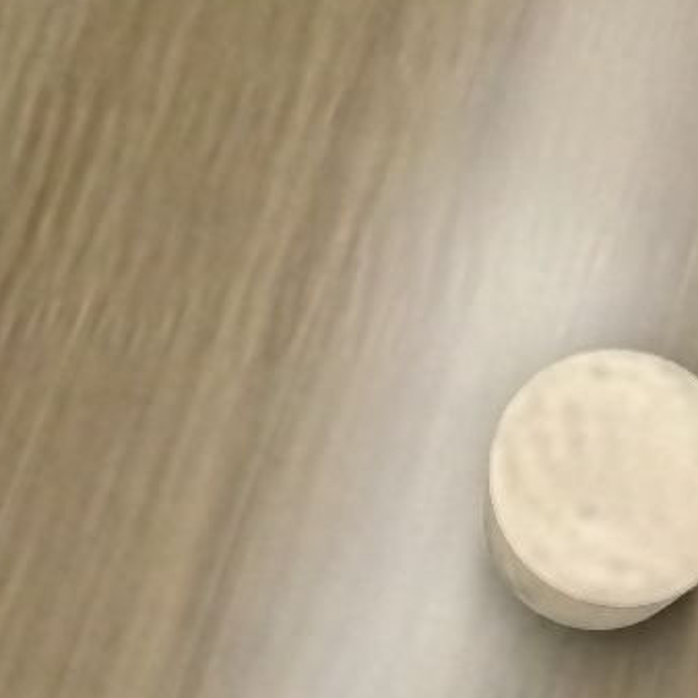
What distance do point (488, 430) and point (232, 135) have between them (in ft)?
0.197

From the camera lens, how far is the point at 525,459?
136 mm

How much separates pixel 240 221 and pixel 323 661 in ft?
0.214

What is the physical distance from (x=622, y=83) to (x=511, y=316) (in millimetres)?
40

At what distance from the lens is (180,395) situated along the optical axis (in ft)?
0.574

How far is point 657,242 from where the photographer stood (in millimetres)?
174

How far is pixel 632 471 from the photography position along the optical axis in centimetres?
13.5

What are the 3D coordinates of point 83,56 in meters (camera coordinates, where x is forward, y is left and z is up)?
(0.193, 0.041, 0.046)

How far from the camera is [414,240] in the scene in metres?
0.178

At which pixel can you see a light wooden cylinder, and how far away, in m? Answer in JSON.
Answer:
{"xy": [604, 482], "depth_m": 0.135}

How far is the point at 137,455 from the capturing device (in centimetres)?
17.3

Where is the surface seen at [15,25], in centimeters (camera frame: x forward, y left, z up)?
(19.6, 5.3, 5.1)

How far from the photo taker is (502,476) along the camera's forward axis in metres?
0.136

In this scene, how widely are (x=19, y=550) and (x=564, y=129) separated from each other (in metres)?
0.100

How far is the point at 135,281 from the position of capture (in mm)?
181
